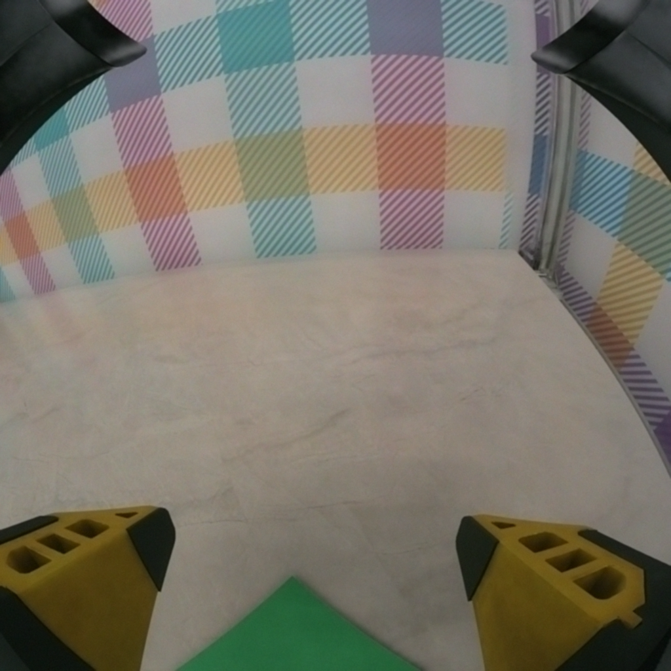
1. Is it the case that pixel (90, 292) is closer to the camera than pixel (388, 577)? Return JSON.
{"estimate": false}
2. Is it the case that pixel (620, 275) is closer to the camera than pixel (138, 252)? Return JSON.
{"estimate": true}
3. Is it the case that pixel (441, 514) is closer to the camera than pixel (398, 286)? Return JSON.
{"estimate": true}
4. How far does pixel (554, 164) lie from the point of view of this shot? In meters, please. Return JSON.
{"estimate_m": 0.325}
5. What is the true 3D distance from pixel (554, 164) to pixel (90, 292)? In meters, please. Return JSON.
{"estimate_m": 0.702}
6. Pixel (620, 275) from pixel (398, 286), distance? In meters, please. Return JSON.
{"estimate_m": 0.270}
